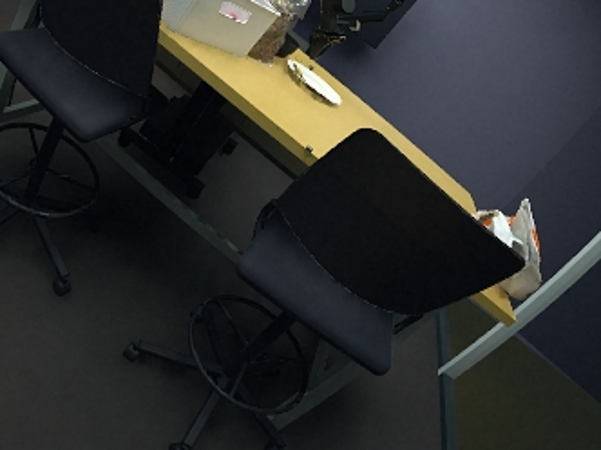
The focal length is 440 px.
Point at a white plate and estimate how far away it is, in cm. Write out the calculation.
Location: (310, 80)
Edge pixels: (288, 62), (338, 102)
Span in pixels = √((338 - 288)² + (102 - 62)²) = 64 px
Physical span ≈ 21.6 cm
Depth = focal length · physical span / span in pixels = 440 · 21.6 / 64 = 148.5 cm
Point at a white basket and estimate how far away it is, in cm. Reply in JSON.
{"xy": [187, 0], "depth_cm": 94.4}
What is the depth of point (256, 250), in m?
1.040
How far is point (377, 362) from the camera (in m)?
1.013
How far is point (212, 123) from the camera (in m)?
2.653
